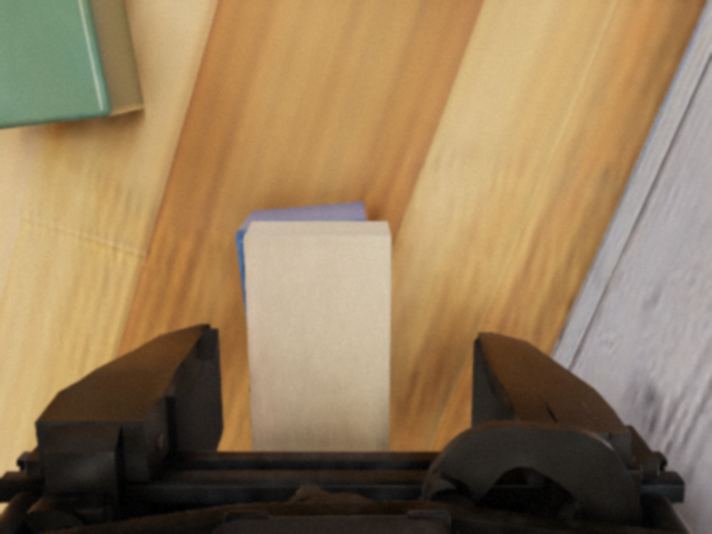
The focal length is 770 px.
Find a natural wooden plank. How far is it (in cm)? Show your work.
Location: (331, 305)
Edges: (247, 335), (390, 335)
Apparent size = 390 − 247 = 143 px
Actual size ≈ 2.9 cm
Distance from the camera = focal length × actual size ÷ apparent size = 770 × 2.9 ÷ 143 = 15.6 cm
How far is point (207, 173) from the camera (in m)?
0.191
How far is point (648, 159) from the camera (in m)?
0.186
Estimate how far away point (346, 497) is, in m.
0.098
